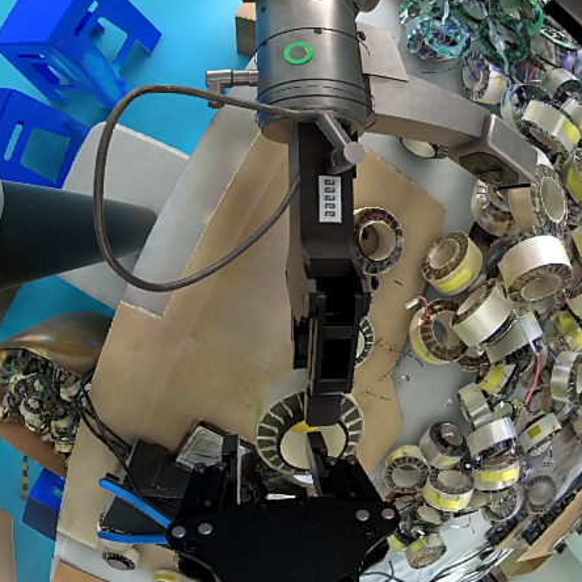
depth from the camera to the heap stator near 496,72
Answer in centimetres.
Maybe 25 centimeters.

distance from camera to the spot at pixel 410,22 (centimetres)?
It's about 26 centimeters away.

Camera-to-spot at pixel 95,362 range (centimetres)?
73 centimeters or so.

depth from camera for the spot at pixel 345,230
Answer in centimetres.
Close to 14 centimeters.

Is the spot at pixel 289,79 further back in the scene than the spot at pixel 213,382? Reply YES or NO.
NO.

